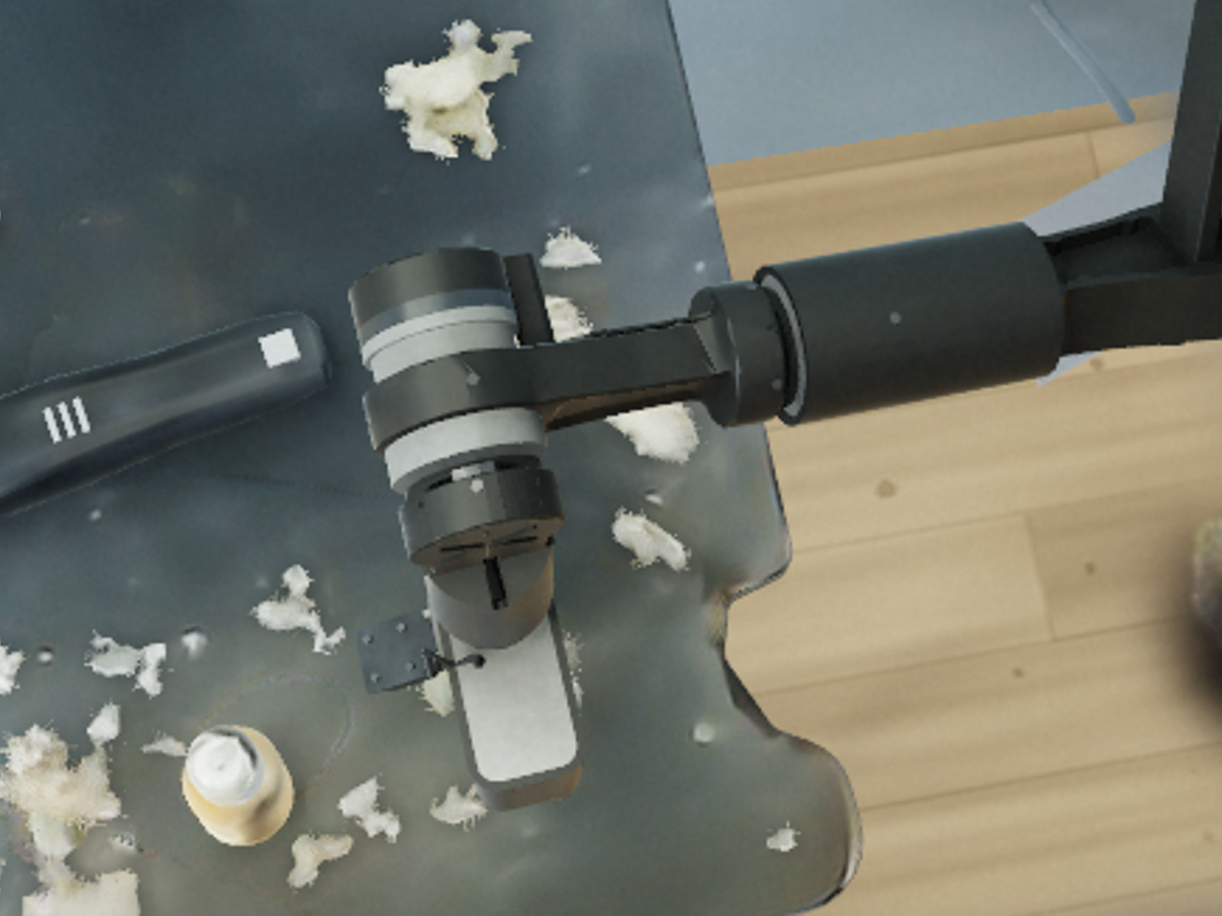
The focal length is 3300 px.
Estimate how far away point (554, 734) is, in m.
1.27
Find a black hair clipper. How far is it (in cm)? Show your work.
Location: (1, 436)
Opposite edges: (116, 362), (147, 457)
Apparent size = sqrt((147 - 116)^2 + (457 - 362)^2) = 100 px
Actual size ≈ 4.4 cm
Distance = focal length * actual size / apparent size = 3300 * 4.4 / 100 = 145.2 cm
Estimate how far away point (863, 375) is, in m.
1.19
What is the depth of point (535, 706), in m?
1.27
